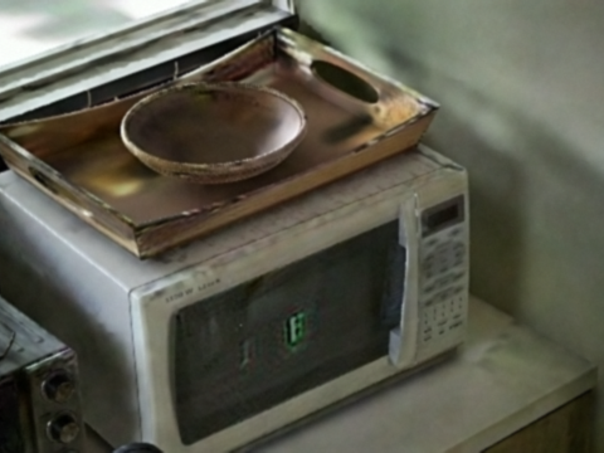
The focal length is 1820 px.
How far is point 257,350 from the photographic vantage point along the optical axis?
2.33 m

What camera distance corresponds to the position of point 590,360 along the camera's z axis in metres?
2.57

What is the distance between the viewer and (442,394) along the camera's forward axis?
2.52m

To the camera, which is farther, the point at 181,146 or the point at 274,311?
the point at 181,146

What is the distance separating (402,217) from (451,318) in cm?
21.1

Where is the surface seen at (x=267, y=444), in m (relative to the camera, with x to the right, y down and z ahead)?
(-0.046, 0.291, 2.430)

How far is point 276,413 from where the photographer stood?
2404 mm

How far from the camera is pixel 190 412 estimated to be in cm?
230.0

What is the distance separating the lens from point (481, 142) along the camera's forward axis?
2594mm

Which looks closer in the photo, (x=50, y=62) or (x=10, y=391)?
(x=10, y=391)

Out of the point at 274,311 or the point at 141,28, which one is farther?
the point at 141,28

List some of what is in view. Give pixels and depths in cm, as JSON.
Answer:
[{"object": "round brown dish", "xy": [188, 122], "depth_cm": 251.4}]

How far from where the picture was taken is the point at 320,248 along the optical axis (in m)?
2.33

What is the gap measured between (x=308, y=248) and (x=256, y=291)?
0.09 m

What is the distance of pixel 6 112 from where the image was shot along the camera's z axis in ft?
8.43

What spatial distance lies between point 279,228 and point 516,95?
1.346ft

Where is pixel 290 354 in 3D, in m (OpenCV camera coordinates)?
(-0.016, 0.166, 2.369)

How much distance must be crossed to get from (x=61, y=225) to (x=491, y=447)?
2.148 ft
